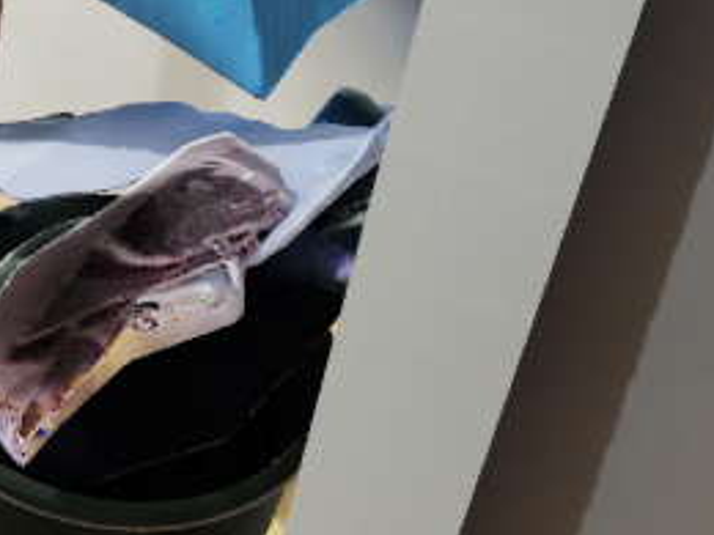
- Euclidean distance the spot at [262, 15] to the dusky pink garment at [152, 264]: 29 centimetres.
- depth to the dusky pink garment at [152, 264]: 156 centimetres.
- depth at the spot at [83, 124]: 177 centimetres.
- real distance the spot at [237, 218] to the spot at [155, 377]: 16 centimetres.
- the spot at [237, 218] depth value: 159 centimetres.
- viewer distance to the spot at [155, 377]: 164 centimetres.
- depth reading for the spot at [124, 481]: 172 centimetres.
